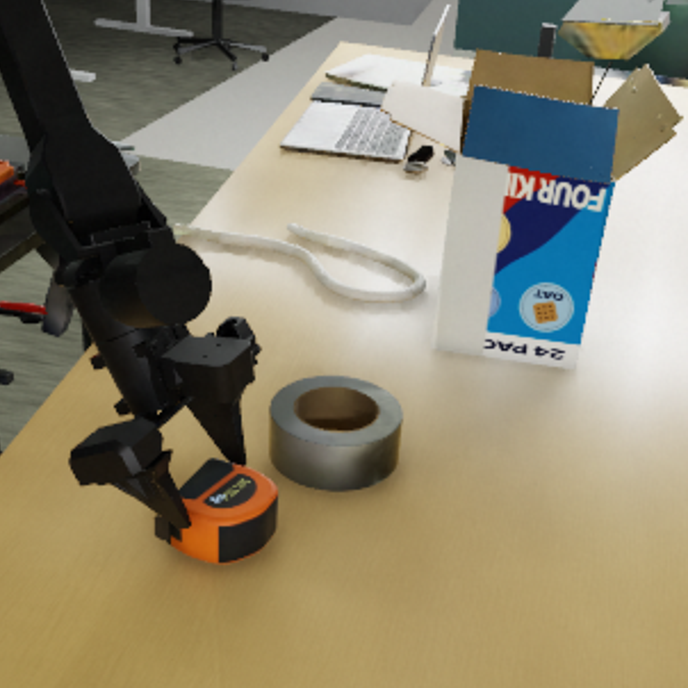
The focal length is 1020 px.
Check which of the white rope at column 418, row 283 and the point at column 397, row 386 is farther from the camera.

white rope at column 418, row 283

Along the viewing direction, how far away is the cardboard box at column 547, row 158? (Unit: centimeters) Just the number.

103.2

closest to cam between the point at column 634, row 388 and the open laptop at column 310, row 135?

point at column 634, row 388

More than 300cm between the camera and the point at column 399, row 208? Return a boolean.

False

depth of the point at column 76, row 108
(Unit: centimeters) Just the number.

78.0

Distance of the point at column 538, row 495 from the lens? (Unit: centimeters) Just the number.

92.4

